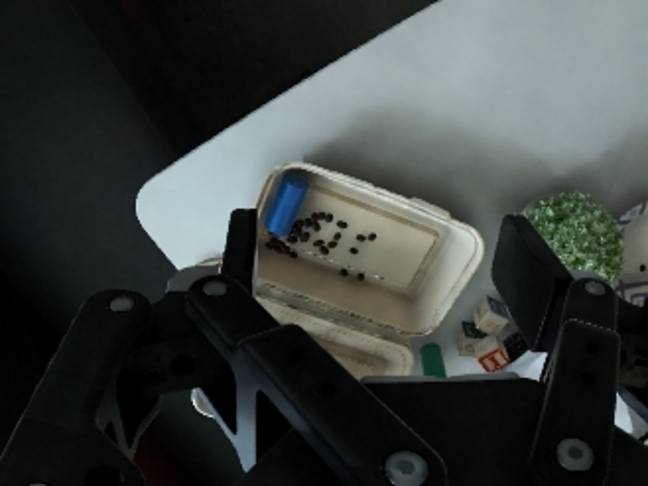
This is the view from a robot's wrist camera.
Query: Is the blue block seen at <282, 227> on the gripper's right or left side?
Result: left
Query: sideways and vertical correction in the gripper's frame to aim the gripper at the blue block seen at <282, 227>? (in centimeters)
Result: left: 2.2 and down: 20.1
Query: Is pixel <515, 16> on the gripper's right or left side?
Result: right
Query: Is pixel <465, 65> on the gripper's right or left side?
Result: right
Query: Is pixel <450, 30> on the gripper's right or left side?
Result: right
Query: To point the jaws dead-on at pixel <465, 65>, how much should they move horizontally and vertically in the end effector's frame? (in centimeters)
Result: right: 15.7 and down: 2.7
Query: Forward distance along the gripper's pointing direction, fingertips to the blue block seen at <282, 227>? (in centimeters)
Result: 39.6
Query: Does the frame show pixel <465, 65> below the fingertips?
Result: no
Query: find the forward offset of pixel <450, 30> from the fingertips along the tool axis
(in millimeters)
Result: 406
